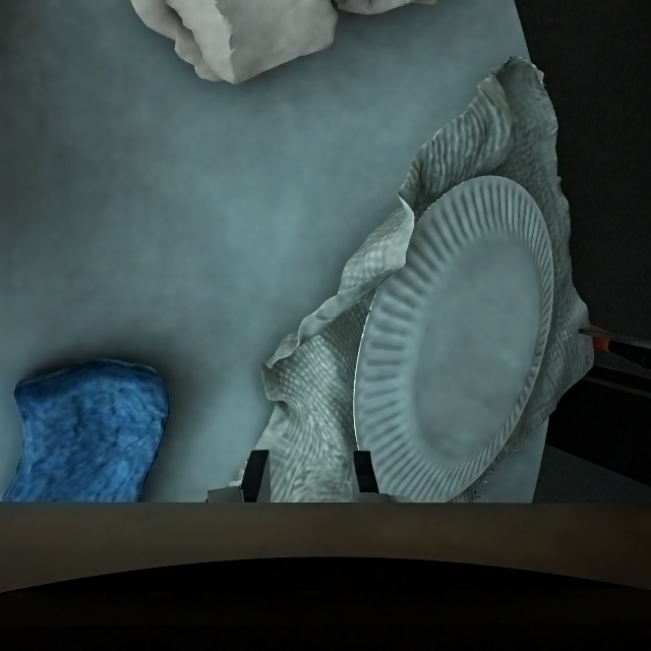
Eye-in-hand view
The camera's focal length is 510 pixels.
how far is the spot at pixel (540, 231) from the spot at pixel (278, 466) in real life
25.0 centimetres

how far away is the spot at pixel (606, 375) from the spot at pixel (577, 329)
60.0 centimetres

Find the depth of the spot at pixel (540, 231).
37.1 centimetres

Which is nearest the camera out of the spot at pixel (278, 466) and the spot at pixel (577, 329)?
the spot at pixel (278, 466)

